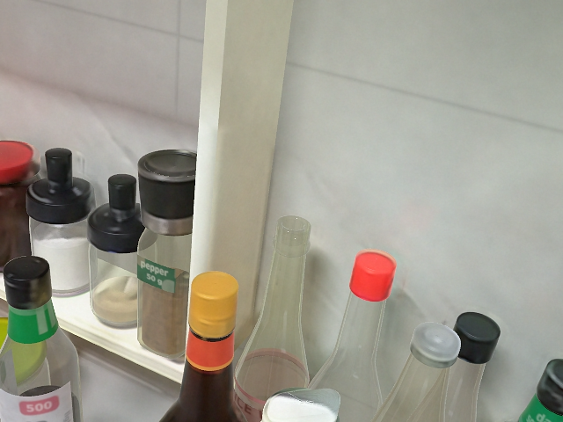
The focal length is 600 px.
[INFO] the clear bottle at [431, 367] / the spot at pixel [251, 301] distance: 240 millimetres.
[INFO] distance between the spot at pixel [10, 149] and the spot at pixel [151, 153]: 203 millimetres.
[INFO] depth at the spot at pixel [10, 149]: 596 millimetres.
[INFO] depth offset the spot at pixel [251, 301] relative to the spot at pixel [151, 153]: 90 millimetres.
[INFO] the spot at pixel [192, 256] behind the clear bottle at [431, 367] (depth): 99 millimetres.
[INFO] camera range to the spot at pixel [131, 192]: 522 millimetres.
